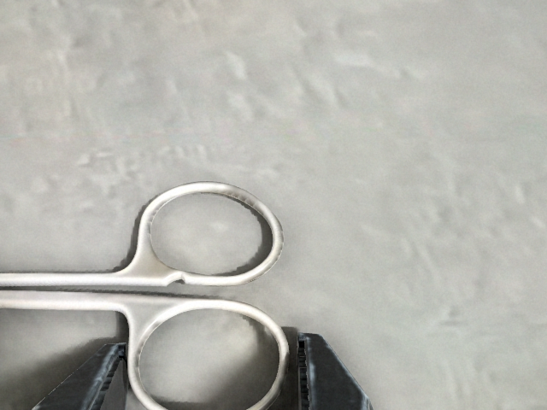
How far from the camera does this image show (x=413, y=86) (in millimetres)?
123

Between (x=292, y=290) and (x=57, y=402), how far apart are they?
41 mm

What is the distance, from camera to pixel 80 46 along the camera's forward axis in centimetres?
12.9

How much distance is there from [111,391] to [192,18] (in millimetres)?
76

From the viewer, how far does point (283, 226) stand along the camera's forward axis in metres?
0.112

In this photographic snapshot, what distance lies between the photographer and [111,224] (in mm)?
113

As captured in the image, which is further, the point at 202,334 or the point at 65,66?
the point at 65,66

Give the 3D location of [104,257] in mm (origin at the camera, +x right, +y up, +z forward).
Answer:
(-29, -9, 111)

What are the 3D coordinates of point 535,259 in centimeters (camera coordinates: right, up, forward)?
(4.4, -0.9, 10.9)

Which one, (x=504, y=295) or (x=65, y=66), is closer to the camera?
(x=504, y=295)

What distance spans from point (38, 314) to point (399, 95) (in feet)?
0.245

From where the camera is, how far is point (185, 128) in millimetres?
120

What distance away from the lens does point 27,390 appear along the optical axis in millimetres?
104

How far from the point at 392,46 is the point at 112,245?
0.065 metres

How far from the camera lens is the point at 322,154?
0.118 m

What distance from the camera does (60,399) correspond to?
8.4 centimetres

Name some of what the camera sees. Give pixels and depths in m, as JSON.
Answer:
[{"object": "small silver scissors", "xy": [148, 317], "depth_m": 0.100}]

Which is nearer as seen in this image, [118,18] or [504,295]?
[504,295]
